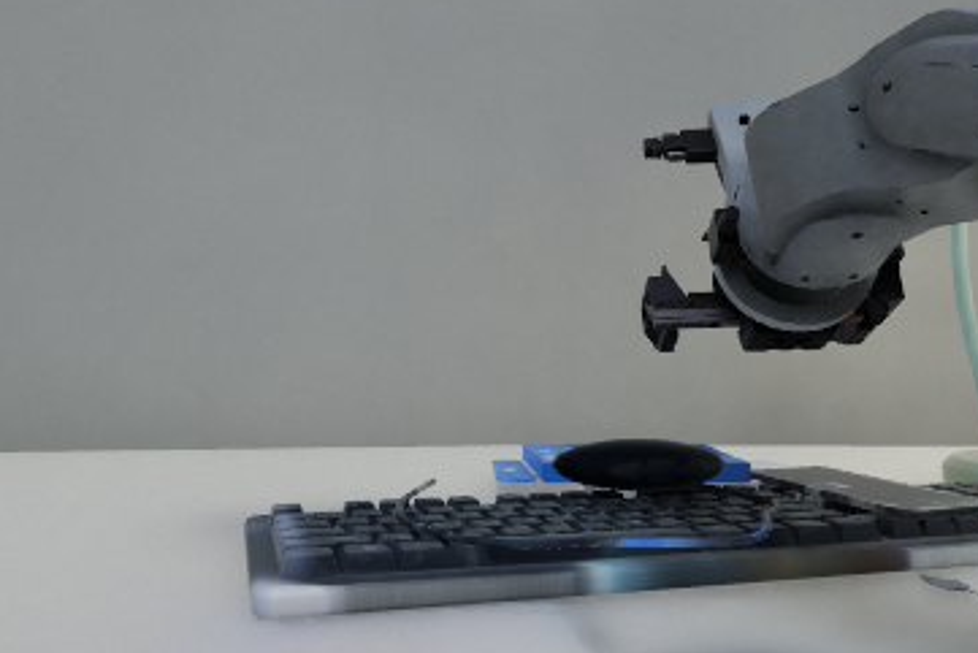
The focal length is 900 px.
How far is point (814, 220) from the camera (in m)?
0.308
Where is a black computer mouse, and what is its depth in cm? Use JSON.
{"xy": [646, 472], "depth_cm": 48.9}
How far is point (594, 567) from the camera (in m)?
0.375
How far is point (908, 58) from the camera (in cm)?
27.8
